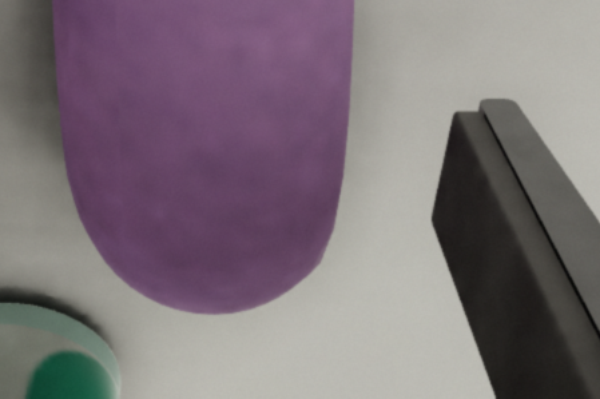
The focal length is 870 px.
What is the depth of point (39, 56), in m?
0.14
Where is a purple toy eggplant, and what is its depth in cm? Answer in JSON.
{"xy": [205, 131], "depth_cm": 9.5}
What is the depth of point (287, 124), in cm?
9.6
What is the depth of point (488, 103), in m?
0.10
